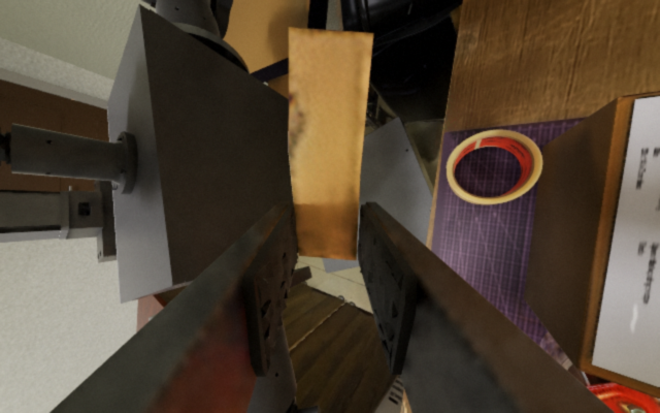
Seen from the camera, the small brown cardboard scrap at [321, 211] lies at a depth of 7 centimetres.
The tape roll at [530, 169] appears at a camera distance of 23 centimetres.
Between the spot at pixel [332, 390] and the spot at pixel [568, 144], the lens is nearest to the spot at pixel [568, 144].
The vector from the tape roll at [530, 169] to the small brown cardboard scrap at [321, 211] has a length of 29 centimetres.
